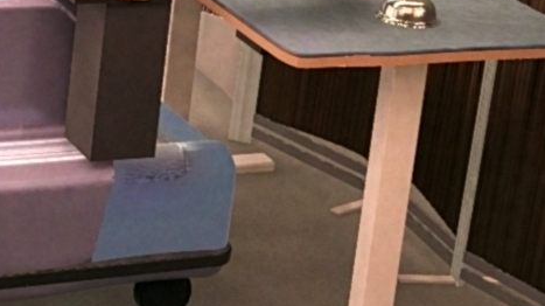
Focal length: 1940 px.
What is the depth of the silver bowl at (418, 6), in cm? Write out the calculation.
Physical span ≈ 10.9 cm
Opposite edges: (381, 5), (436, 14)
Span in the image = sqrt((436 - 381)^2 + (14 - 5)^2) = 56 px
Depth = focal length * physical span / span in the image = 1940 * 10.9 / 56 = 377.6 cm
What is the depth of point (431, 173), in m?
4.562
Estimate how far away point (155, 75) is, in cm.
384.9
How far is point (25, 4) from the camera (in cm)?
387.9
